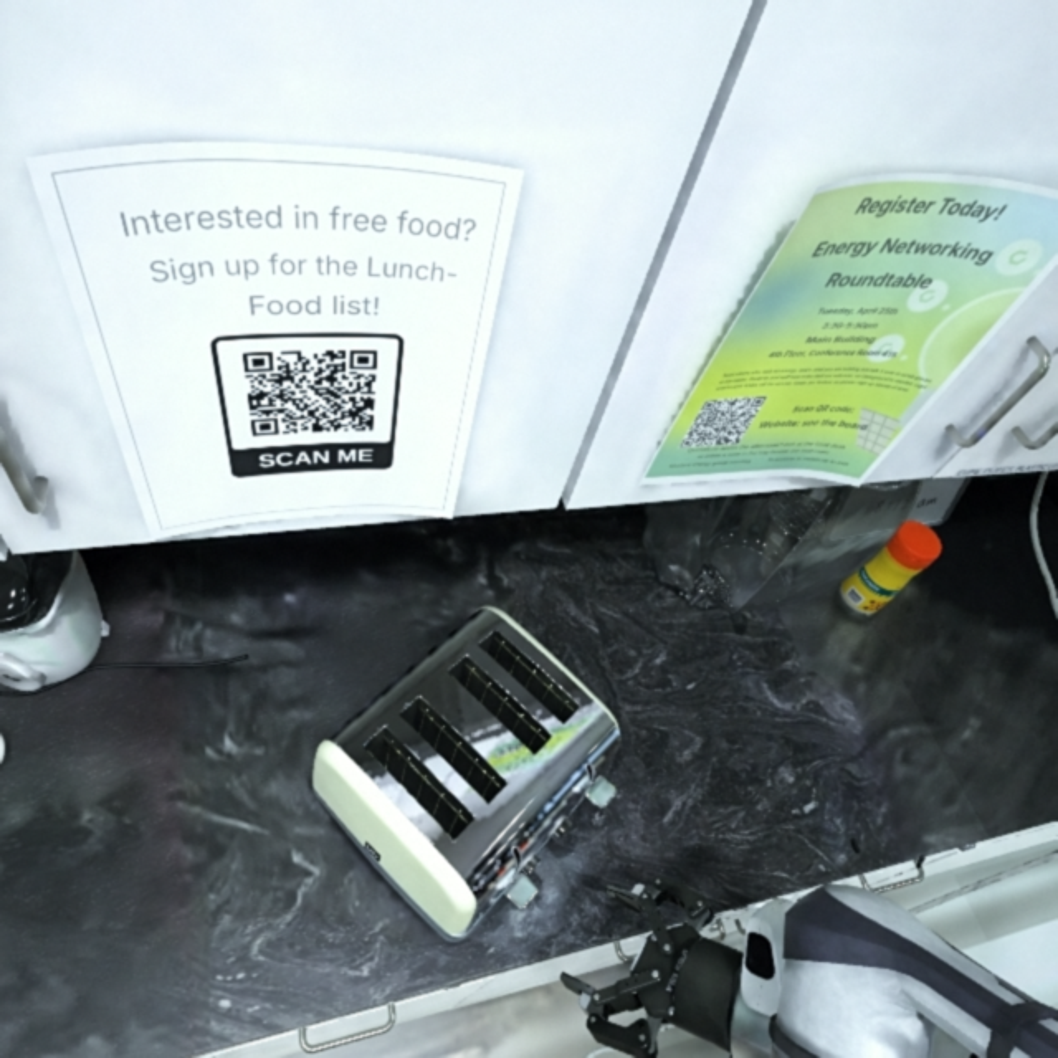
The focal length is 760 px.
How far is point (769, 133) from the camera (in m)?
0.394
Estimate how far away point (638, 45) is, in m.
0.343
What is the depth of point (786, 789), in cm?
103.3
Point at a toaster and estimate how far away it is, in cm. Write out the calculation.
Pixel: (457, 777)
Edges: (374, 867), (583, 685)
Apparent span = sqrt((583 - 374)^2 + (867 - 685)^2) = 277 px
Physical span: about 30.5 cm
Distance = focal length * physical span / apparent span = 760 * 30.5 / 277 = 83.7 cm
